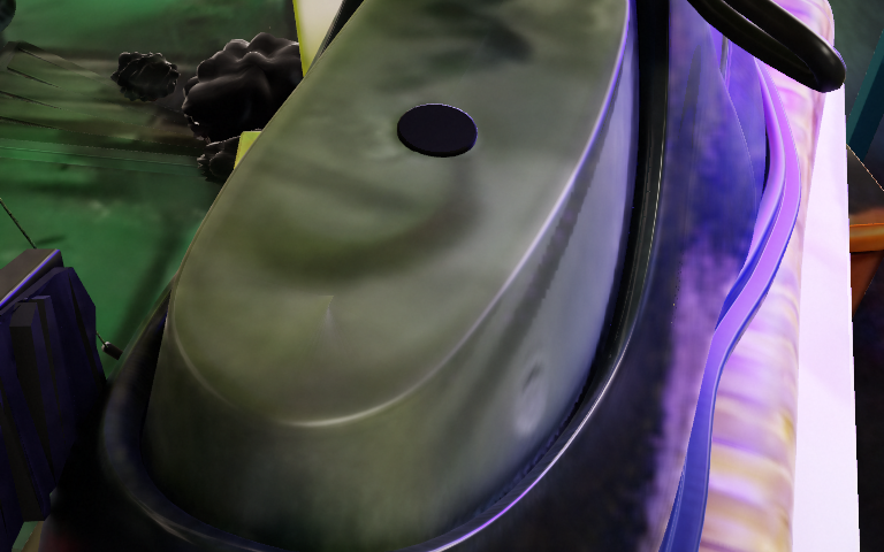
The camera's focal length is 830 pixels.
the spot at pixel (736, 78) horizontal side vs hand - right
the spot at pixel (639, 228) horizontal side vs hand - right
the spot at pixel (766, 4) horizontal side vs hand - right
viewer distance to the spot at pixel (639, 228) - 12.0 centimeters
the spot at pixel (736, 78) vertical alignment error from the gripper axis, hand camera - up by 0.3 centimeters
Up or down in image to aim the fingers at the spot at pixel (766, 4) - up
